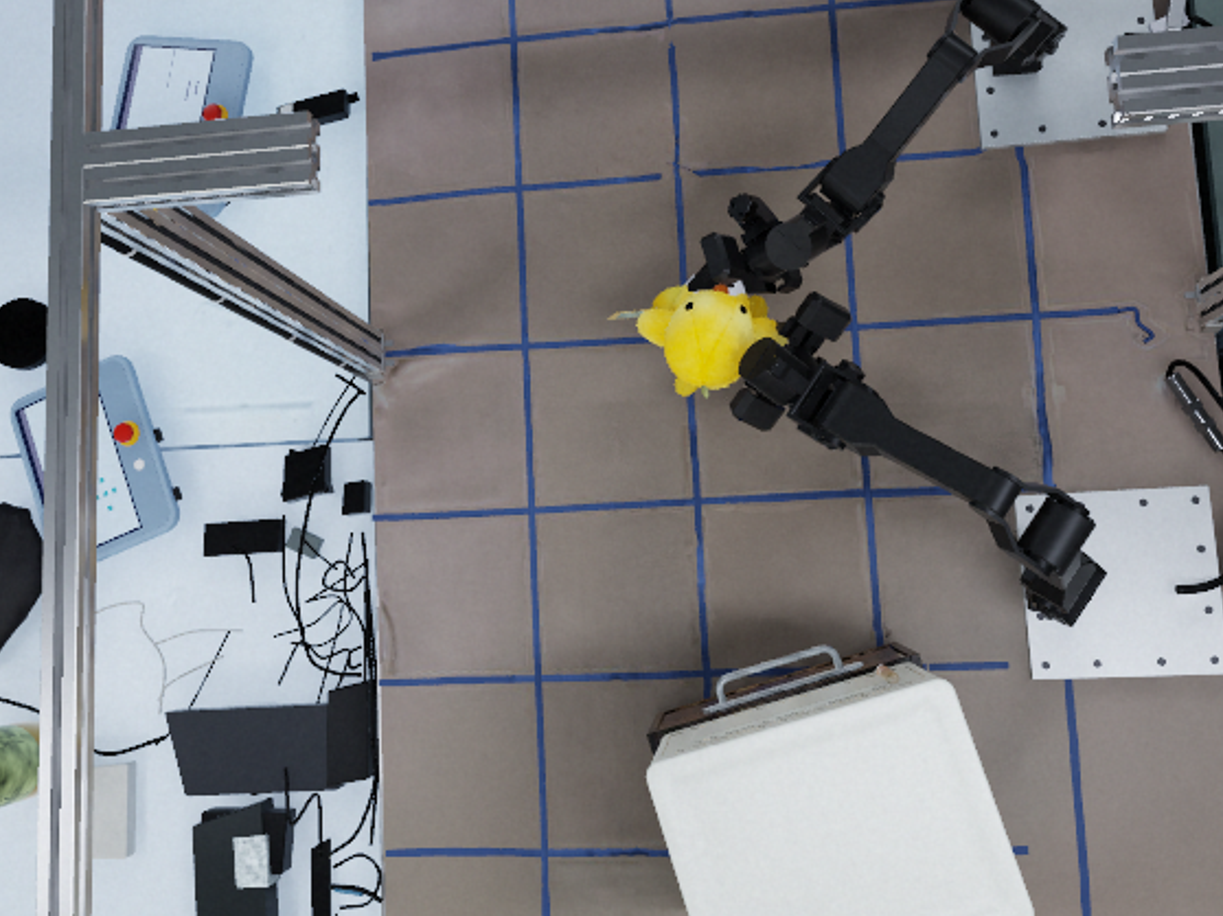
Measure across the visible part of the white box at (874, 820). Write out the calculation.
Real span ≈ 32.7 cm
Endpoints: (679, 881), (988, 785)
Span in pixels = √((988 - 679)² + (881 - 785)²) = 324 px
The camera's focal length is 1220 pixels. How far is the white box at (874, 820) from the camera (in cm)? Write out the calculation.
Depth = focal length × real span / span in pixels = 1220 × 32.7 / 324 = 123.1 cm
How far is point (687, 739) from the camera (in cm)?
139.0
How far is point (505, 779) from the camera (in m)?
1.736
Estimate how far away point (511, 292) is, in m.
1.827
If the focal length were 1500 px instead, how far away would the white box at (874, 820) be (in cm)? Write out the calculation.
Depth = focal length × real span / span in pixels = 1500 × 32.7 / 324 = 151.4 cm
